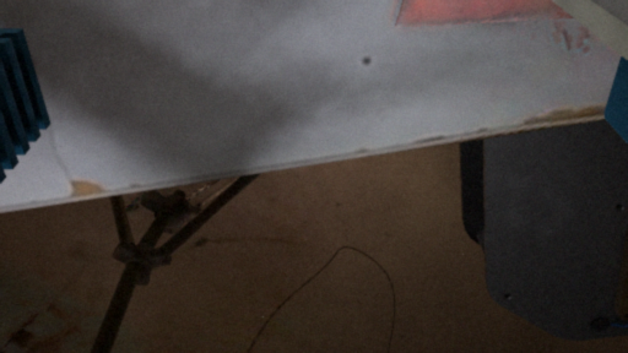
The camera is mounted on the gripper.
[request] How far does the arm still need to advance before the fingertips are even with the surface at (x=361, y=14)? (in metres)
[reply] About 0.125 metres.
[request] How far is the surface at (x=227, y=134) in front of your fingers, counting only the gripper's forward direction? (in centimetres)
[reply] Around 12.4 centimetres to go.
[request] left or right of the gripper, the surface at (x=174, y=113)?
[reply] The surface at (x=174, y=113)? left.
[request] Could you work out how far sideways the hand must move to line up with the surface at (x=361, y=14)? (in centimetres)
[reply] I'd say 1.5 centimetres to the right.
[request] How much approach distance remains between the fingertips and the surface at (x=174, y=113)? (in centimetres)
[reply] Looks like 12.3 centimetres.
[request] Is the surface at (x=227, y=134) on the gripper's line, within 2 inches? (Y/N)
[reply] N
